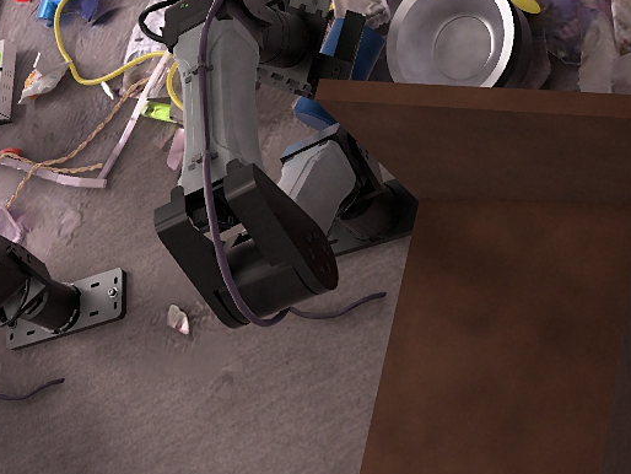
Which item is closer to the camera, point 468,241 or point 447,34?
point 468,241

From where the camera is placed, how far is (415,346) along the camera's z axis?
83.5 centimetres

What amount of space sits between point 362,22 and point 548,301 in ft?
1.194

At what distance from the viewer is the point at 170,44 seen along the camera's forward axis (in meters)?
0.807

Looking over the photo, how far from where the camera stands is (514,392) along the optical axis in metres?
0.775

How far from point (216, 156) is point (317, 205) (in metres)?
0.151

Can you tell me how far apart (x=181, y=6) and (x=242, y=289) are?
273 millimetres

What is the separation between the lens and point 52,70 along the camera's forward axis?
1.401 m

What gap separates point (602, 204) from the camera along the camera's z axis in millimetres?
796

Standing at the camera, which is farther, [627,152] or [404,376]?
[404,376]

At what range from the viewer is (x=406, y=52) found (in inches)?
40.10

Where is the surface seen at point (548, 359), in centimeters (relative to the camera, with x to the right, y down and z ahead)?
(19.3, 10.1, 77.2)

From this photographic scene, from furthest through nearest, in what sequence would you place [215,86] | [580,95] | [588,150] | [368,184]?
[368,184]
[215,86]
[588,150]
[580,95]

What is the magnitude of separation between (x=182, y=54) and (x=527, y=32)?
38.8 centimetres

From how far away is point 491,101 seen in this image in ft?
2.220

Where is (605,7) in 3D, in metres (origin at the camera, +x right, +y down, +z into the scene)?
(0.306, -0.241, 0.984)

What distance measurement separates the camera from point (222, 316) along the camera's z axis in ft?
2.408
